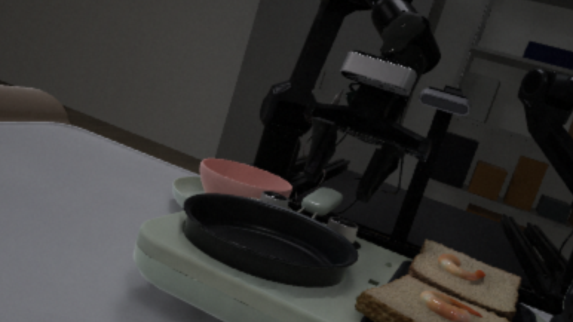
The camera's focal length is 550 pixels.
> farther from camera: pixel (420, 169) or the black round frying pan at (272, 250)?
Pixel (420, 169)
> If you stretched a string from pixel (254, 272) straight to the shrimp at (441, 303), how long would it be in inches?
5.6 inches
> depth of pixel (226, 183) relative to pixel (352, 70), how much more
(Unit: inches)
4.1 inches
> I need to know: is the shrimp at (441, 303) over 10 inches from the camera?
Yes
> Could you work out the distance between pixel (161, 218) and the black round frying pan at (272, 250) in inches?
4.4 inches
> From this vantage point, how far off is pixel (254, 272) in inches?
16.7 inches
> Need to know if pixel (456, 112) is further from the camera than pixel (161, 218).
Yes
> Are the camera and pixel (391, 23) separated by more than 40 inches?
No
